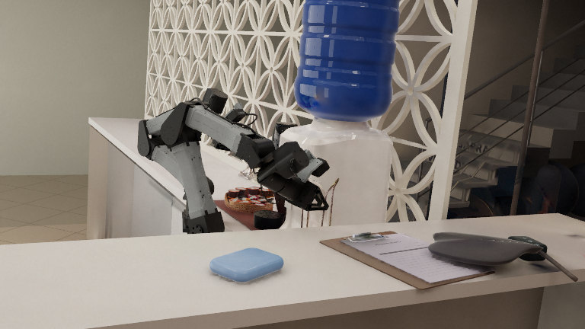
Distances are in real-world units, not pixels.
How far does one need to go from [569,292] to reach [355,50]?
1018mm

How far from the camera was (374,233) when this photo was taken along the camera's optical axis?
1.529 metres

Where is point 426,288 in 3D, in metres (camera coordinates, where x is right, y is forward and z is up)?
(0.263, 1.202, -0.242)

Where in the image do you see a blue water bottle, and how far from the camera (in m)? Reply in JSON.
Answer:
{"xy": [365, 58], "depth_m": 1.679}

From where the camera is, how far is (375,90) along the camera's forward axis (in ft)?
5.597

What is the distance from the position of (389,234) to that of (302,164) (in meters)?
0.310

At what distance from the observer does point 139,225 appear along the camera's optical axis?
3.212m

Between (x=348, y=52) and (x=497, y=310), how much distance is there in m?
0.936

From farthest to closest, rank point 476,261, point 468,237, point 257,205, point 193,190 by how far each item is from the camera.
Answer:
point 257,205, point 193,190, point 468,237, point 476,261

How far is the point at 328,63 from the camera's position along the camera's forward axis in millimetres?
1693

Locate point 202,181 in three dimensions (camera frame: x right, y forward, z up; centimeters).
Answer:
(-23.2, 159.3, -4.4)

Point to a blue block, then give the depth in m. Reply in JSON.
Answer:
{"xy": [234, 263], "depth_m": 1.172}

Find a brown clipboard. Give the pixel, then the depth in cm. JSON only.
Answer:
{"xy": [432, 268], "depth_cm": 130.9}

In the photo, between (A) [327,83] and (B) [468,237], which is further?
(A) [327,83]

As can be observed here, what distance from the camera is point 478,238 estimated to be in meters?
1.421

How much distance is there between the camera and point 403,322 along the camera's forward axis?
174.7 cm

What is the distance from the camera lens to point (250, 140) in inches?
57.18

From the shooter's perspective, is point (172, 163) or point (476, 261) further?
point (172, 163)

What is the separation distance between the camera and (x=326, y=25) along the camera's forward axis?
168.3cm

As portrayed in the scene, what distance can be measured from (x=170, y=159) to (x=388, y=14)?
881 mm
